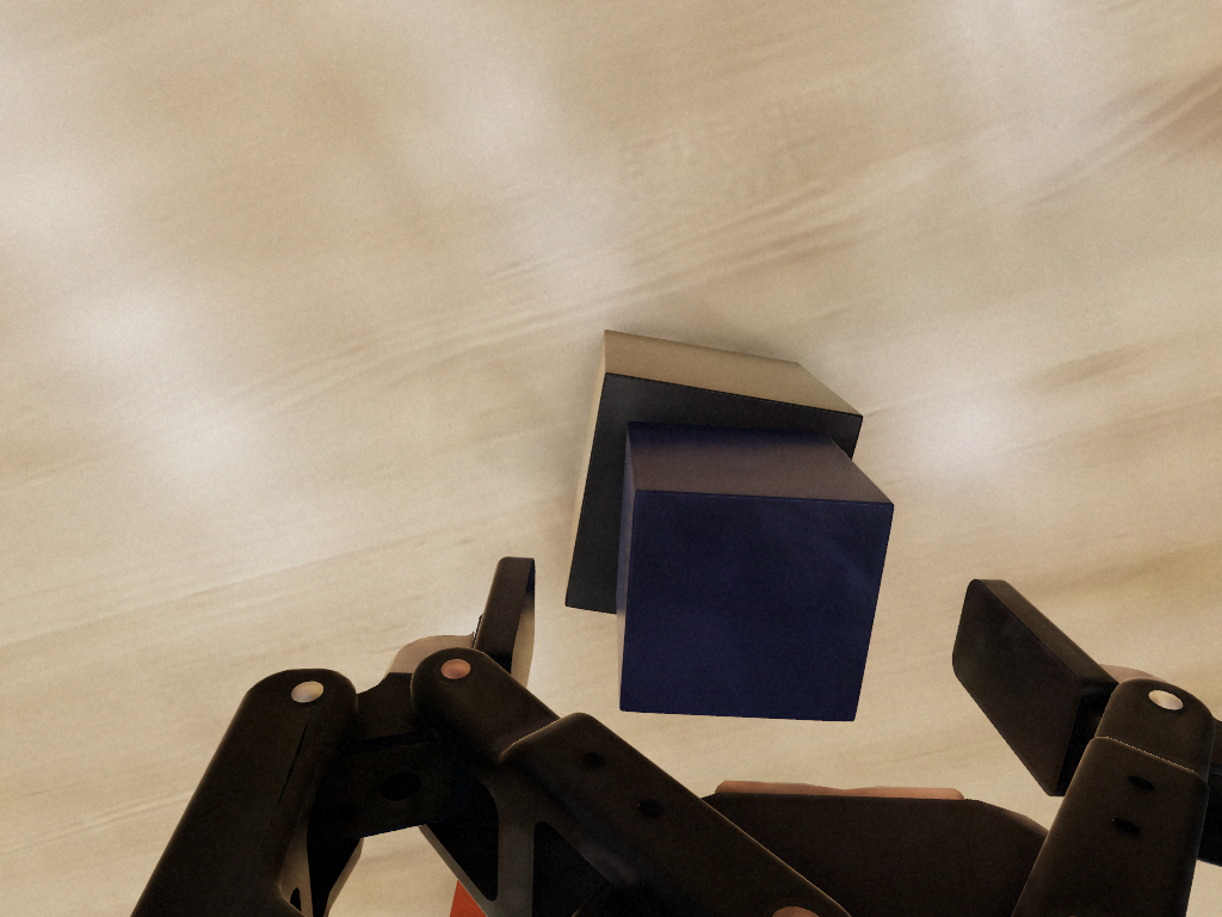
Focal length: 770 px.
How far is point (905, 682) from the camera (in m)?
0.295
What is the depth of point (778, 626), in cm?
15.3
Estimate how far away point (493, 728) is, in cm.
9.6
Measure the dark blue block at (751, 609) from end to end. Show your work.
Actual span ~ 6.6 cm
Endpoints: (746, 717), (761, 428)
Span in the image = sqrt((761 - 746)**2 + (717 - 428)**2) = 289 px
